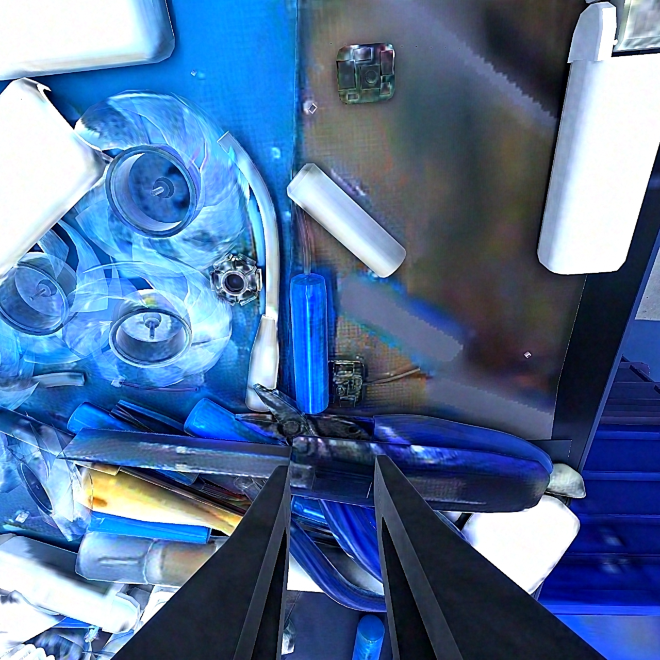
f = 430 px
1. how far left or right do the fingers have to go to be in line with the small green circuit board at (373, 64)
Roughly 0.013 meters right for the small green circuit board at (373, 64).
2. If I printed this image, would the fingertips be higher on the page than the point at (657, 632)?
Yes.
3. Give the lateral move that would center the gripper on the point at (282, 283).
That's 0.016 meters left.
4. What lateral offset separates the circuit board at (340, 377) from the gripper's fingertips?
My estimate is 0.005 meters right.
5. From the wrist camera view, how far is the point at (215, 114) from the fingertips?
I'd put it at 0.108 meters.
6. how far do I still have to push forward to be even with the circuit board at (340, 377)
0.055 meters more.
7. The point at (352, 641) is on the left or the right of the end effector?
Should be right.
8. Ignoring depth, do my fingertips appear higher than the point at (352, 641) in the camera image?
Yes.
